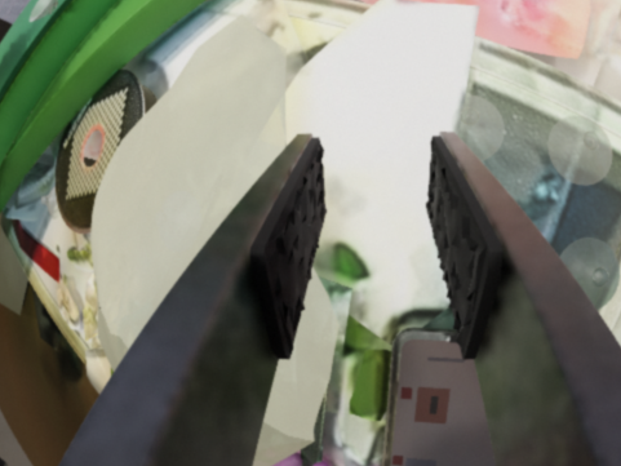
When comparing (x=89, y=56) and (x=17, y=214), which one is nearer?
(x=89, y=56)

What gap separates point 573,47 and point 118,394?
398 mm

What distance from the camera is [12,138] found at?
0.273m

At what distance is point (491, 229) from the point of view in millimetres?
44

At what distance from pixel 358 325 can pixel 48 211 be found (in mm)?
386

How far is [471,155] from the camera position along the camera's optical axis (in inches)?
2.62

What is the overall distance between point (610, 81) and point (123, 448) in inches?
17.67

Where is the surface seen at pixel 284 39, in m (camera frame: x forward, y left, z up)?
(0.238, 0.022, 0.142)

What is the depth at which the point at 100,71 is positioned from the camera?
10.66 inches

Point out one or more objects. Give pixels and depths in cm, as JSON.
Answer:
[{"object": "suction cup", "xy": [566, 143], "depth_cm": 15.7}]

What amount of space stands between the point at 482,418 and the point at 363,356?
0.259 ft

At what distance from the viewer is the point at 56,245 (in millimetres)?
342

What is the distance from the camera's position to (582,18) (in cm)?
23.8

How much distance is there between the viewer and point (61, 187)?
299mm

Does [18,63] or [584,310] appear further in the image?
[18,63]

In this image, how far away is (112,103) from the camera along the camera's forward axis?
0.893ft

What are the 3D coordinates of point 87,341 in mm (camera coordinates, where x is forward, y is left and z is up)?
(310, 233, -111)

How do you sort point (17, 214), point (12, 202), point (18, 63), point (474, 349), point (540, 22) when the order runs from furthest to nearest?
1. point (12, 202)
2. point (17, 214)
3. point (540, 22)
4. point (18, 63)
5. point (474, 349)
